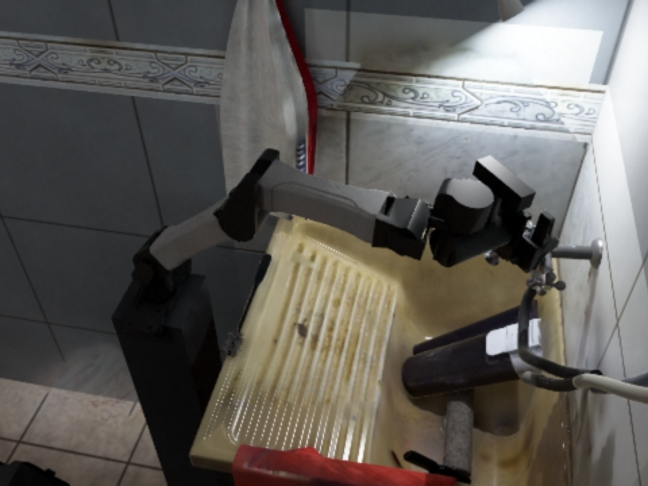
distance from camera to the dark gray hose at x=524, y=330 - 1131 millimetres
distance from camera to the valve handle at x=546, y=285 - 1031 millimetres
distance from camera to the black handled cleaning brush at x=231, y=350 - 1205 millimetres
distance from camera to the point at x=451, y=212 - 893 millimetres
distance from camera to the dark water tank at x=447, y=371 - 1392 millimetres
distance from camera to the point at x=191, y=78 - 1319 millimetres
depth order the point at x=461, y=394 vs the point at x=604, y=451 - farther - the point at x=461, y=394
